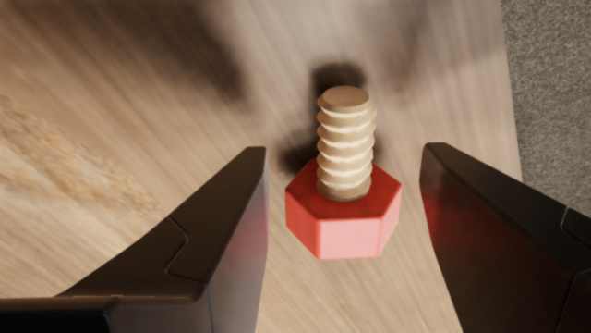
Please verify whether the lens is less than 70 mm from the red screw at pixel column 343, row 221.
no

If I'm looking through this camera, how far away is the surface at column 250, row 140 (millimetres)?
128 mm

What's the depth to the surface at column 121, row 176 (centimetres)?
13.5 cm

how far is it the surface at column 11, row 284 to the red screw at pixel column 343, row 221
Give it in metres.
0.121 m

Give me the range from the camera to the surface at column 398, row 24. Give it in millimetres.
105 mm

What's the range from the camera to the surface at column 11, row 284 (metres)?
0.173 m

